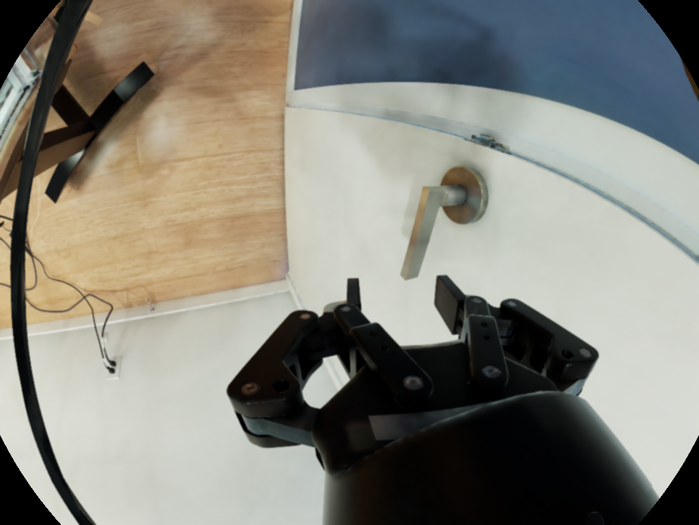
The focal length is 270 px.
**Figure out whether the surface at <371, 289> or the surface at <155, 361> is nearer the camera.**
the surface at <371, 289>

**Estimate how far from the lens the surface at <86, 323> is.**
0.881 metres

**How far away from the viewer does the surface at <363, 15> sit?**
0.383 metres

